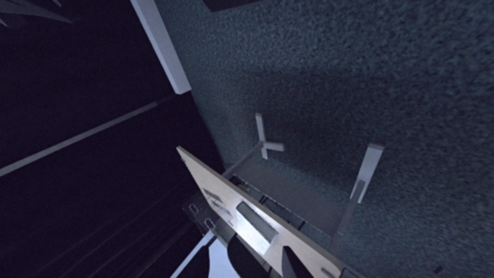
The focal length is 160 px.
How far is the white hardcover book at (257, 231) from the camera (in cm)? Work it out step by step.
Real span: about 15.0 cm
Edges: (236, 212), (271, 244)
Apparent span = sqrt((271 - 236)^2 + (244 - 212)^2) = 47 px
Distance = focal length * real span / apparent span = 160 * 15.0 / 47 = 51.1 cm
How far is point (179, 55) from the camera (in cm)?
156.0
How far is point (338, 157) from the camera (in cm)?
95.6
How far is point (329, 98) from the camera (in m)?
0.802
